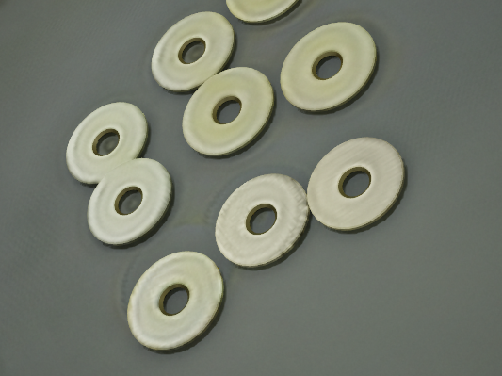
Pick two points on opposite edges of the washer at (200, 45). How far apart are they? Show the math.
Actual size ≈ 3.1 cm
Edges: (155, 79), (230, 24)
Size in pixels = sqrt((230 - 155)^2 + (79 - 24)^2) = 93 px
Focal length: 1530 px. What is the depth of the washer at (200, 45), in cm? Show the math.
Distance from the camera = focal length * actual size / size in pixels = 1530 * 3.1 / 93 = 51.0 cm
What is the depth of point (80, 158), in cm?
50.3
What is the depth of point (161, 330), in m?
0.451
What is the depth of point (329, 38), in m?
0.478
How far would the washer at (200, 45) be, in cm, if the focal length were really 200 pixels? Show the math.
Distance from the camera = focal length * actual size / size in pixels = 200 * 3.1 / 93 = 6.7 cm
